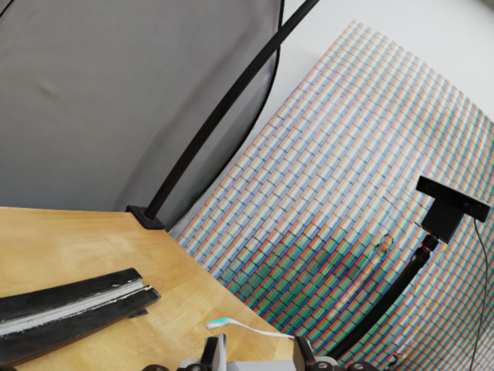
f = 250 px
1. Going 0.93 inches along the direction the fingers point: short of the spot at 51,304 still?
Yes.
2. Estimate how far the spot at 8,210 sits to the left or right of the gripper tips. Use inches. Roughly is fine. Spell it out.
Left fourteen inches.
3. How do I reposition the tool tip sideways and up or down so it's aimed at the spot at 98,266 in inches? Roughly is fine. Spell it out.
Left nine inches, then up zero inches.
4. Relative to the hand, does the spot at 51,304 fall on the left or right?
Left.
